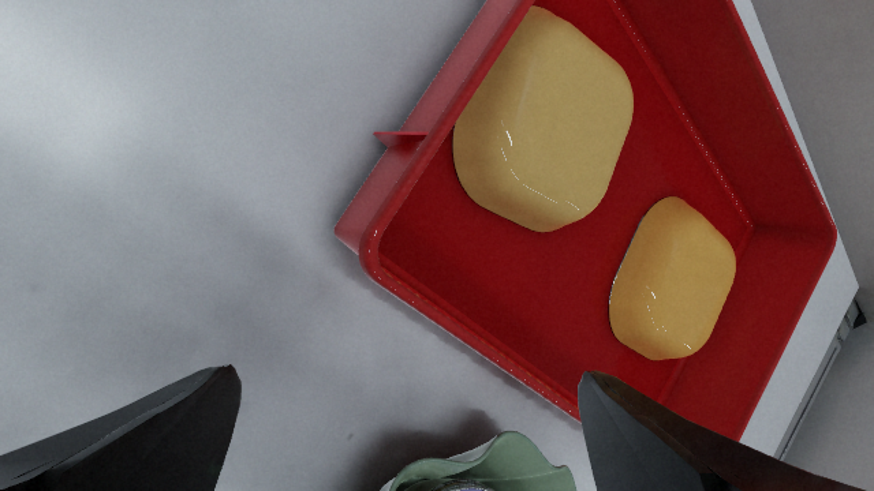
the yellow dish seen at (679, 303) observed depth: 49.2 centimetres
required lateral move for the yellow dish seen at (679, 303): right
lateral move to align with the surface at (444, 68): right 1.1 centimetres
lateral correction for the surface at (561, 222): right 9.6 centimetres
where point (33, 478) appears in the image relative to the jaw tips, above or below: below
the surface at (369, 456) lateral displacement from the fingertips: left 3.8 centimetres
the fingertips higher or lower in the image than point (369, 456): higher
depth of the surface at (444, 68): 34.5 centimetres
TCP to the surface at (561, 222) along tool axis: 23.6 centimetres
